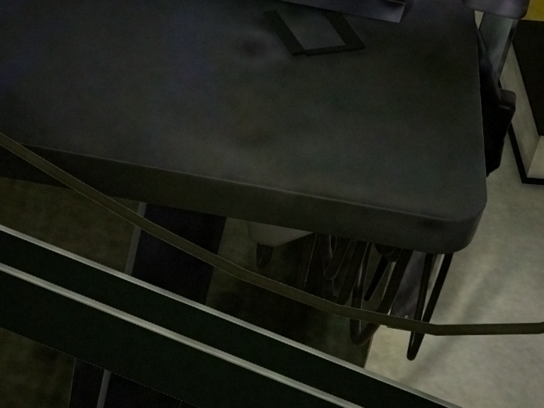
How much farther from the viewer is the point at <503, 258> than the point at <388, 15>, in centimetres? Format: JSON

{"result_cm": 33.6}

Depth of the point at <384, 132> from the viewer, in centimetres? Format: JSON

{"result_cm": 94.8}

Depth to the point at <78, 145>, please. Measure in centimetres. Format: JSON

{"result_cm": 89.7}

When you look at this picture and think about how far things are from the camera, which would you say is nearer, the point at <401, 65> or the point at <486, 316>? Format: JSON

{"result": "point at <401, 65>"}

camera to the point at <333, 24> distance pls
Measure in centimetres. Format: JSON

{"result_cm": 99.8}

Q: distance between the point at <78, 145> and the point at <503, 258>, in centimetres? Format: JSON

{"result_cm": 50.9}

